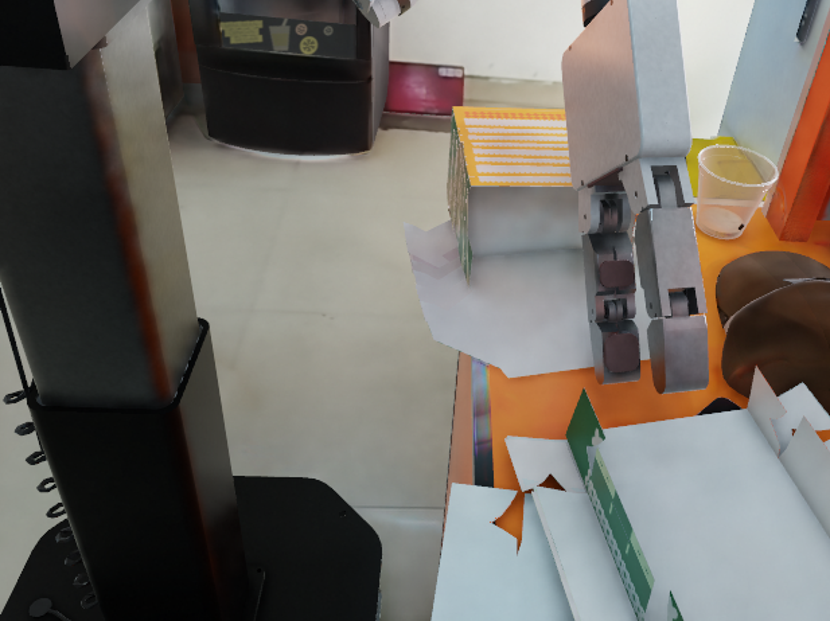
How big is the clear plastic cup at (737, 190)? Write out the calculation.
Actual size ≈ 11.2 cm
Opposite edges: (735, 237), (739, 146)
Size in pixels = √((739 − 735)² + (237 − 146)²) = 91 px
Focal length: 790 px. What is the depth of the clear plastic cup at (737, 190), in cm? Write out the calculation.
Depth = focal length × actual size ÷ size in pixels = 790 × 11.2 ÷ 91 = 97.2 cm
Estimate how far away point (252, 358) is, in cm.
191.7
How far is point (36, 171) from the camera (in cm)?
62.1
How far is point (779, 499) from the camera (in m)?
0.627
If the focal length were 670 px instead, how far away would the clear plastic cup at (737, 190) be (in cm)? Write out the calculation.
Depth = focal length × actual size ÷ size in pixels = 670 × 11.2 ÷ 91 = 82.5 cm
